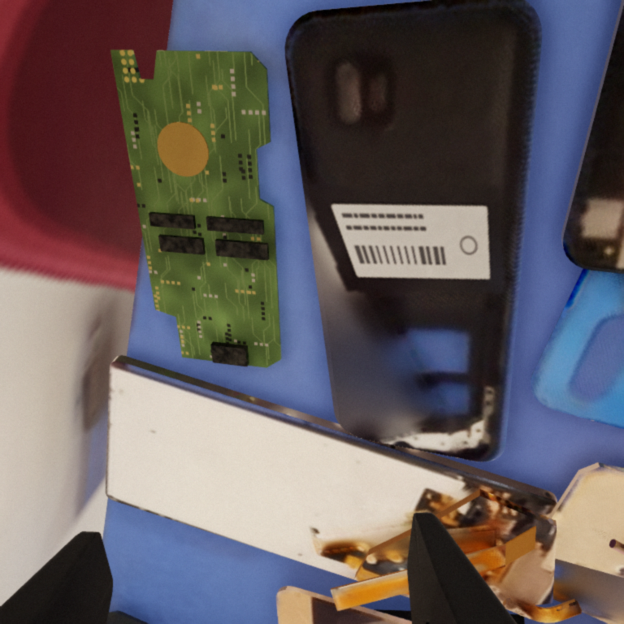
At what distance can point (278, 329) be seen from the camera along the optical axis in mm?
184

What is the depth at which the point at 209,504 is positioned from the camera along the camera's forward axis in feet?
0.758

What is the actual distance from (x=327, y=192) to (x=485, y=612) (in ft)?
0.361

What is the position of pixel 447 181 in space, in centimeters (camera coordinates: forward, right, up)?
(14.6, 3.4, 3.2)

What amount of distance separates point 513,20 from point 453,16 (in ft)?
0.041

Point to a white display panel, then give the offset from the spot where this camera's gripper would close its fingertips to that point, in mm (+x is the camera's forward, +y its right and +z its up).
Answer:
(215, 479), offset (128, -28, -26)

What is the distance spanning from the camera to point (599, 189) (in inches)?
5.39

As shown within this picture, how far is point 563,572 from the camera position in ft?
0.691

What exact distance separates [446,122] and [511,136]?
0.015m

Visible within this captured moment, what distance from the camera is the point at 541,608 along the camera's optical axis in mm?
212

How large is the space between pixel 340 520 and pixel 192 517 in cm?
6.2

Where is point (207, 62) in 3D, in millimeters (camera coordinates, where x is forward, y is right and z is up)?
(148, -26, 63)

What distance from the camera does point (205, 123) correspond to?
15.6 cm

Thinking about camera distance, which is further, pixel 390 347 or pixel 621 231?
pixel 390 347

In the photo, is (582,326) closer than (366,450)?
Yes

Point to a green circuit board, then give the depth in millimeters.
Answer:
(205, 272), 180 millimeters

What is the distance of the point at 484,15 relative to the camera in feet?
0.413

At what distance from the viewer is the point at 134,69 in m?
0.153

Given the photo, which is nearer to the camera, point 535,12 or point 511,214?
point 535,12
